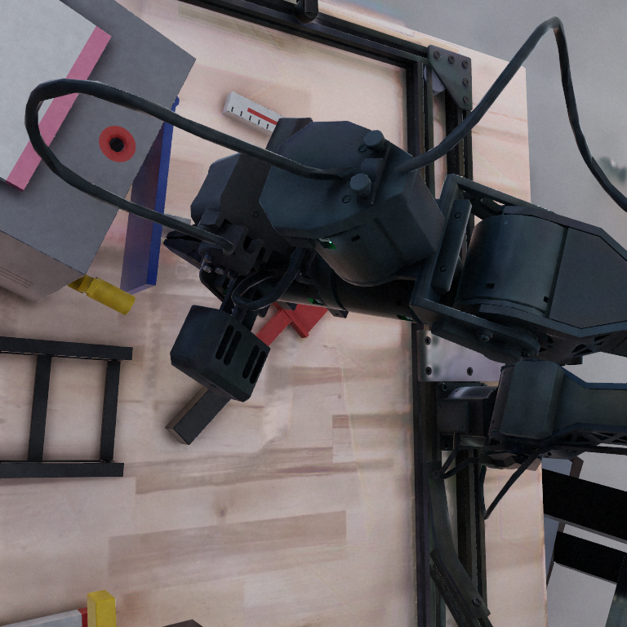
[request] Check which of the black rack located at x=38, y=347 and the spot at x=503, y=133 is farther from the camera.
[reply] the spot at x=503, y=133
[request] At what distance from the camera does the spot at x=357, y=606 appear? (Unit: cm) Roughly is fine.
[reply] 65 cm
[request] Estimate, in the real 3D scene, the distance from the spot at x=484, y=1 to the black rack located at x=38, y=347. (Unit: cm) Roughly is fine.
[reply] 195 cm
